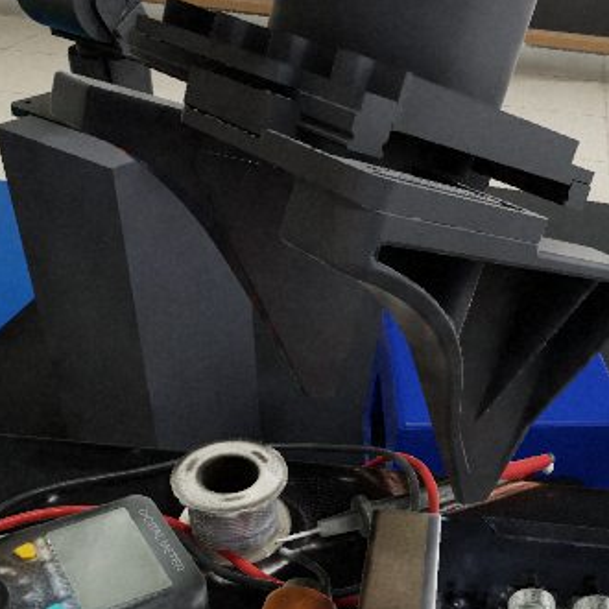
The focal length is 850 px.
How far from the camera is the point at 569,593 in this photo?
293mm

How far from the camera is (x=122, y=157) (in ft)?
2.354

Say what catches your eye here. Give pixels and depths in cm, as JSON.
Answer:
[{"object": "solder wire spool", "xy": [211, 482], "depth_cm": 35.3}]

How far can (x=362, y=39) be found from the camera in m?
0.181

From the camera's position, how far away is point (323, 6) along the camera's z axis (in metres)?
0.184

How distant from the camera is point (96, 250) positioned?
0.758 m

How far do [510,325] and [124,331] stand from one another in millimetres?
615

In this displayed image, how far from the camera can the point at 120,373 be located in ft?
2.687

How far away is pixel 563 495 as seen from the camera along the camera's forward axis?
1.198ft

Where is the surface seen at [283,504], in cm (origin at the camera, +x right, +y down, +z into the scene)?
(-0.9, 8.6, 36.3)

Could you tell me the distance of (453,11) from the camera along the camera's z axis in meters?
0.179

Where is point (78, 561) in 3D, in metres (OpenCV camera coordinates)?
(-0.078, 0.091, 0.306)

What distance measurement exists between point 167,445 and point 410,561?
60.4 cm
